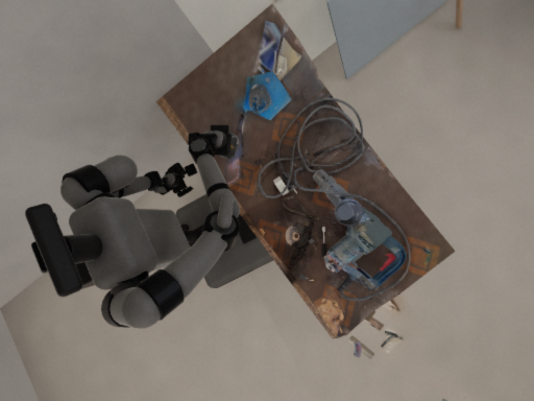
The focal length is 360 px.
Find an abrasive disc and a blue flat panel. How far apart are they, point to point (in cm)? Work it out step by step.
Abrasive disc: at (291, 238), depth ≈ 129.8 cm
Blue flat panel: at (277, 93), depth ≈ 132.6 cm
Gap in the image plane ≈ 53.4 cm
Depth gap = 132.6 - 129.8 = 2.8 cm
Total distance = sqrt(gap in the image plane^2 + depth gap^2) = sqrt(53.4^2 + 2.8^2) = 53.5 cm
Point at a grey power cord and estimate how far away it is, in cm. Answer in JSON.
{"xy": [291, 186], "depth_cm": 127.9}
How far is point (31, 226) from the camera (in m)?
0.658
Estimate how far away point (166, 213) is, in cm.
112.3
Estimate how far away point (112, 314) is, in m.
0.782
